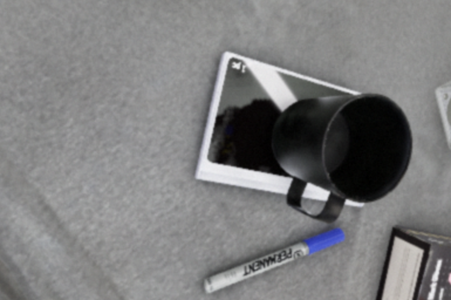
**Would the black cup seen at (x=311, y=147) make it through a 20 centimetres-wide passage? Write 1 for yes and 0 for no.**
1

**Estimate depth: the permanent marker seen at (x=230, y=274). Use centimeters.**
about 36.9 centimetres

